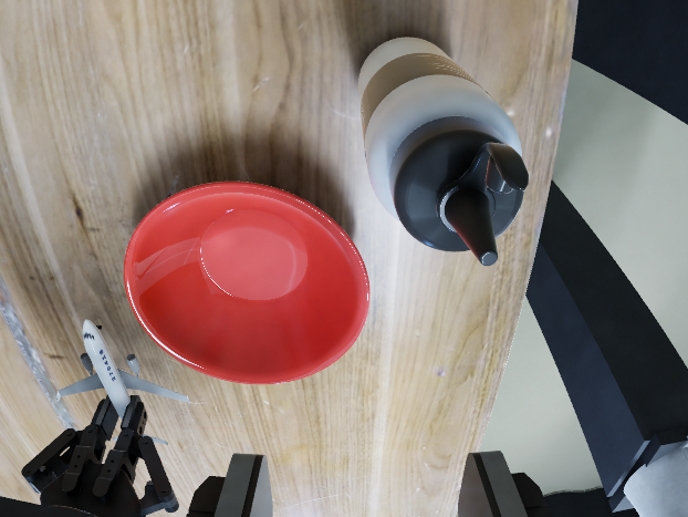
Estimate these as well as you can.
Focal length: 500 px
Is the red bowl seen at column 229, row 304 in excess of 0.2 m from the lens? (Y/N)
Y

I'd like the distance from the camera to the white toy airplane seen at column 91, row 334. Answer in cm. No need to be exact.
Around 33 cm.

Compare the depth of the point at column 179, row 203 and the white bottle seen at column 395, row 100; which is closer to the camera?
The closer one is the white bottle seen at column 395, row 100.

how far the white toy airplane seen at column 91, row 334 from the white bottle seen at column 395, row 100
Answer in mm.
Best guess: 275 mm.

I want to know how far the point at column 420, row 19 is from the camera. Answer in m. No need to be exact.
About 0.28 m.

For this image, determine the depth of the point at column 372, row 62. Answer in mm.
260 mm.

